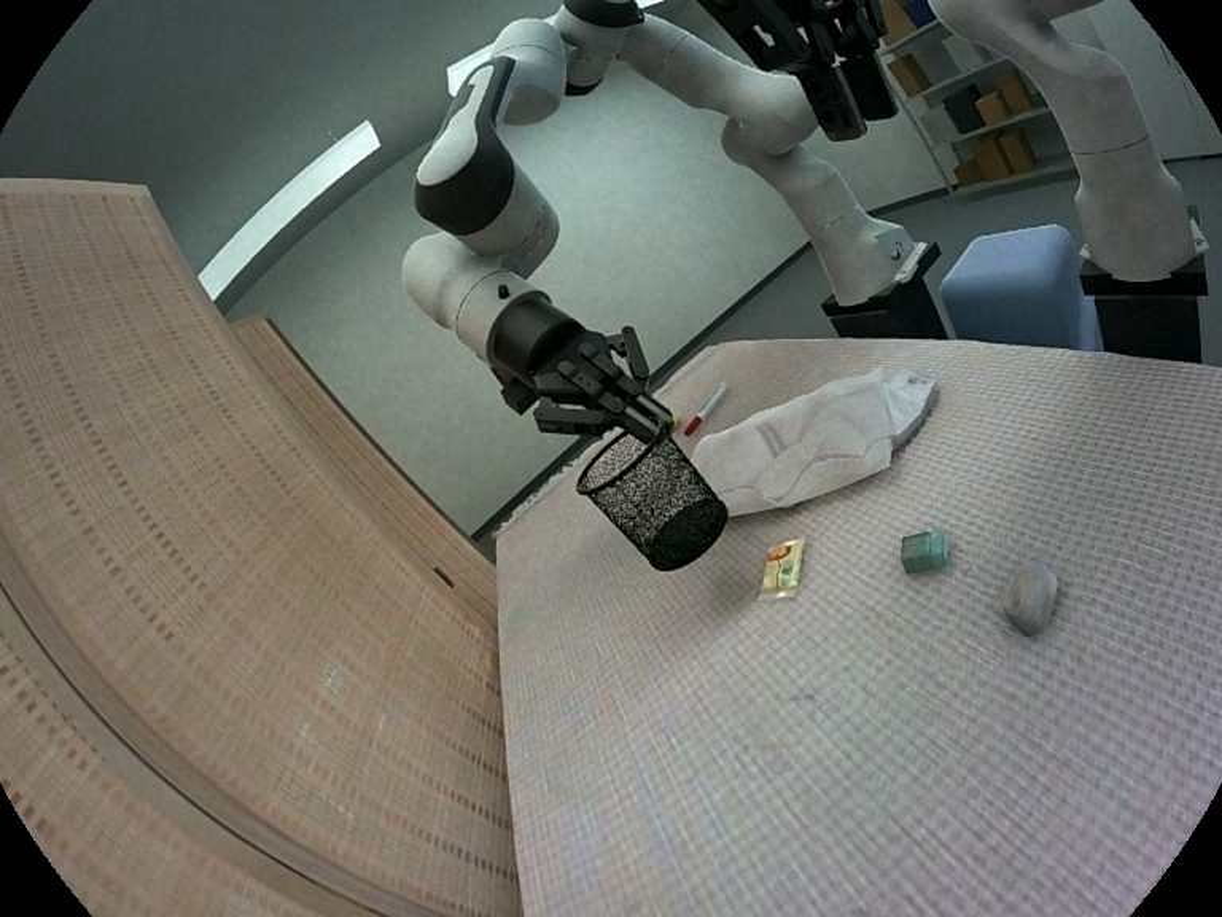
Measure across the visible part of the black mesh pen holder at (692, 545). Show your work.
True span ≈ 7.8 cm
Edges: (622, 532), (691, 462)
Span in pixels = √((691 - 622)² + (532 - 462)²) = 98 px
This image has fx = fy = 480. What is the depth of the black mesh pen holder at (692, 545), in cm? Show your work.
Depth = focal length · true span / span in pixels = 480 · 7.8 / 98 = 38.2 cm
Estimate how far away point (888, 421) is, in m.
0.422
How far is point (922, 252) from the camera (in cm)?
66.4
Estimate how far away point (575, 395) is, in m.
0.401
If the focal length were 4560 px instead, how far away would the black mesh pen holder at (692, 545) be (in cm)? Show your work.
Depth = focal length · true span / span in pixels = 4560 · 7.8 / 98 = 362.9 cm
